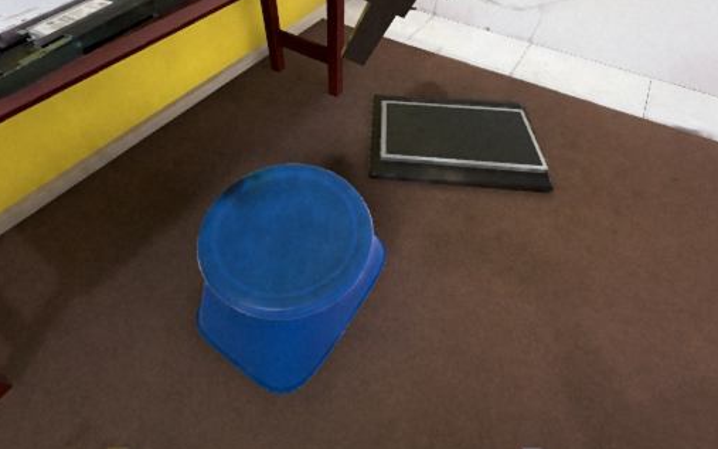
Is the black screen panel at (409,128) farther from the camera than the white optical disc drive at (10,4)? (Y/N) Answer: Y
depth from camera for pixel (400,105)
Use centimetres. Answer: The distance from the camera to pixel (400,105) is 106.3 cm.
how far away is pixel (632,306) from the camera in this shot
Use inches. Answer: Looking through the camera, pixel (632,306) is about 30.4 in away.
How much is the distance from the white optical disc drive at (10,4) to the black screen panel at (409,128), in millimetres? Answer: The estimated distance from the black screen panel at (409,128) to the white optical disc drive at (10,4) is 852 mm.
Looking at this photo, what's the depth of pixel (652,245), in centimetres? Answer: The camera sees pixel (652,245) at a depth of 85.7 cm.
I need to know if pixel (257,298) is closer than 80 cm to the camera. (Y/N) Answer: Y
